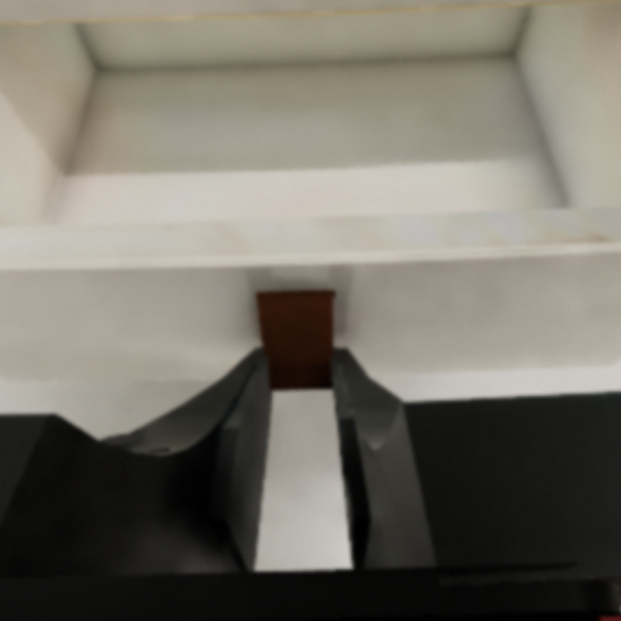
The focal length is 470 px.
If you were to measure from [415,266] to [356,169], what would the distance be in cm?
12.3

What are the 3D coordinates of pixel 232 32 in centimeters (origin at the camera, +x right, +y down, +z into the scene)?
(-4.0, -14.7, 25.2)

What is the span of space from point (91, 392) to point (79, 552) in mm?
342

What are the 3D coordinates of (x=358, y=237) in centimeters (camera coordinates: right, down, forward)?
(1.2, -1.8, 11.5)

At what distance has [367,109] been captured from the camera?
9.61 inches

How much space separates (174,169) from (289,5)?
9.7 centimetres

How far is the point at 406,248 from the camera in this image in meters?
0.113

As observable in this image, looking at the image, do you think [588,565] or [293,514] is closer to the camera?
[588,565]

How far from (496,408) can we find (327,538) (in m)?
0.293

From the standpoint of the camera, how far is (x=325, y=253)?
0.372 feet

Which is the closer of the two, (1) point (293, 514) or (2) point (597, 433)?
(2) point (597, 433)

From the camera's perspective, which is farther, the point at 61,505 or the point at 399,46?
the point at 399,46

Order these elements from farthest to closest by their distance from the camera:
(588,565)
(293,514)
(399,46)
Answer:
(293,514) > (399,46) > (588,565)

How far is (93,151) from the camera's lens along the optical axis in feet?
0.778

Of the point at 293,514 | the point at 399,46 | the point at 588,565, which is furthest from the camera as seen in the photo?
the point at 293,514

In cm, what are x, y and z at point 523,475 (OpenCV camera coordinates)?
(1.5, 1.2, 3.2)

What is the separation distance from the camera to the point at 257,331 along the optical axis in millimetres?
144

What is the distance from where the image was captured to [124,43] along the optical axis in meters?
0.257

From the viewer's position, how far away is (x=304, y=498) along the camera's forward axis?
1.003 feet

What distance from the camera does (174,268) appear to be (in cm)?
11.5

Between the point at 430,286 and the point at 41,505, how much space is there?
0.104 meters

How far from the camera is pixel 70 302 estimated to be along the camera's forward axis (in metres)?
0.130
